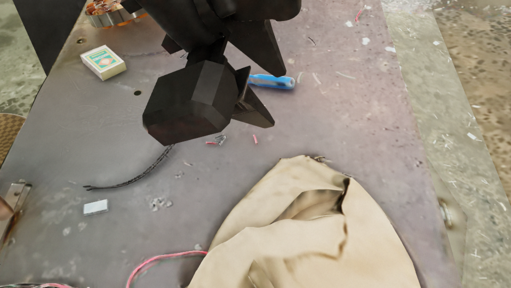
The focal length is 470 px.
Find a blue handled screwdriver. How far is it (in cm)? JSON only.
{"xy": [257, 80], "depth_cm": 56.8}
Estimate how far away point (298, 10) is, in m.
0.301
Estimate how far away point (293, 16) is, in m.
0.300
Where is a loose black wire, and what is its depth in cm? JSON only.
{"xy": [118, 185], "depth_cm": 47.6}
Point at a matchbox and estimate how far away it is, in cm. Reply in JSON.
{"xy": [102, 64], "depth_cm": 59.1}
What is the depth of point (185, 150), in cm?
50.9
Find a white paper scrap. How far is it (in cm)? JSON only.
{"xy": [100, 206], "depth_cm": 45.9}
